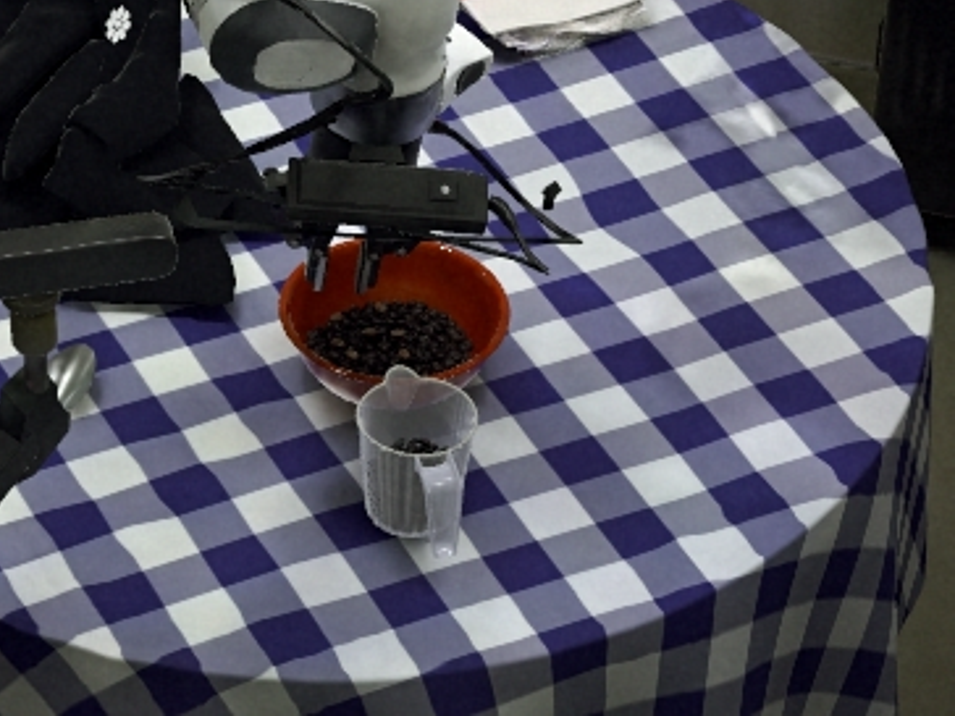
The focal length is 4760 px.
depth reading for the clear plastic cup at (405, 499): 11 feet.
